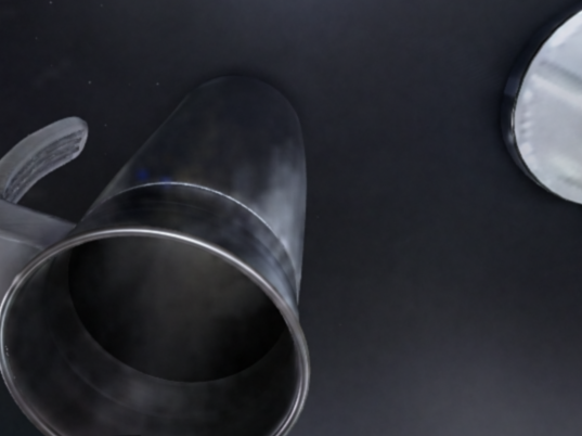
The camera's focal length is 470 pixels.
From the viewpoint of this photo, the tall grey metallic container at (150, 278) is 220 mm away.
Pixel (376, 203) lies at roughly 354 mm from the camera.
The depth of pixel (102, 249) is 191 mm.
Pixel (123, 2) appears at a camera distance of 292 mm.
The distance between the lens and pixel (42, 270) is 125 mm.
The distance between the lens and pixel (483, 191) is 351 mm.
Between pixel (310, 179) and pixel (455, 427), the greater distance from the camera belongs to pixel (455, 427).
